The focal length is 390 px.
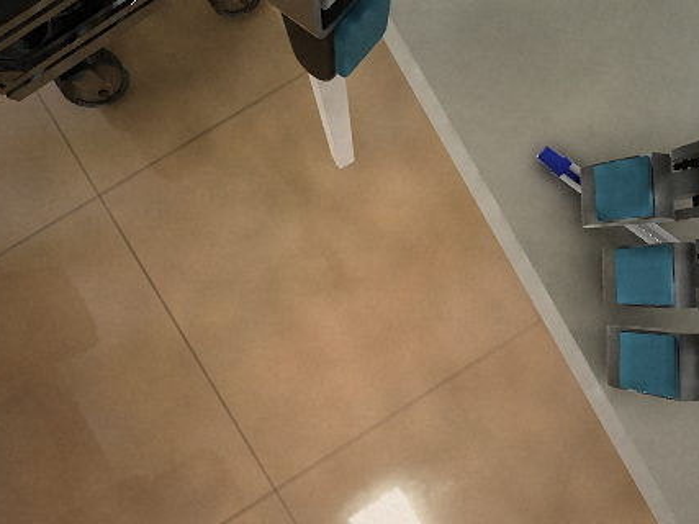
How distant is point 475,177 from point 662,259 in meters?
0.079

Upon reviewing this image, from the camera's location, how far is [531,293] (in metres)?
0.185

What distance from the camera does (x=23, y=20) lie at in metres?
0.627

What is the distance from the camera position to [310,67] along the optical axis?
0.380ft

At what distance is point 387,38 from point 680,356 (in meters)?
0.186

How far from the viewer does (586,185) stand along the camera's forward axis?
15.3cm

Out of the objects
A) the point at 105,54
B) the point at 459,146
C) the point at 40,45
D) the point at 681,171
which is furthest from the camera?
the point at 105,54

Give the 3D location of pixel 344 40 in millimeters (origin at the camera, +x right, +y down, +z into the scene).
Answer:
(-1, -55, 97)

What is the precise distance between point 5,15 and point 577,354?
0.849 metres

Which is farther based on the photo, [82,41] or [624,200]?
[82,41]

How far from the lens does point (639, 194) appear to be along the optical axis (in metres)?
0.137

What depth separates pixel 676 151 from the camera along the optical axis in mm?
134

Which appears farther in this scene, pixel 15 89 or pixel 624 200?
pixel 15 89

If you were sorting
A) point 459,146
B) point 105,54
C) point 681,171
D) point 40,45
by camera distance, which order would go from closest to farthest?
point 681,171
point 459,146
point 40,45
point 105,54

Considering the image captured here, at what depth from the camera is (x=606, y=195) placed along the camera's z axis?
14.5 centimetres

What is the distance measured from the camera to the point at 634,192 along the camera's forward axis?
0.138 m

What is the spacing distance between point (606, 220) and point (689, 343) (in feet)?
0.172

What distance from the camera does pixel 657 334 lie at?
13.7cm

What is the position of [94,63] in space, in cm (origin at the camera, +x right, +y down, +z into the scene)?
(-52.5, -41.2, 84.3)

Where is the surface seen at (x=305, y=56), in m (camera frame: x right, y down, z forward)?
(-0.012, -0.059, 0.112)

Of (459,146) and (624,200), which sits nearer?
(624,200)

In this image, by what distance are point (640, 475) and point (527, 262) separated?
0.366ft

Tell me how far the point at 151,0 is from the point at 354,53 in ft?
2.688
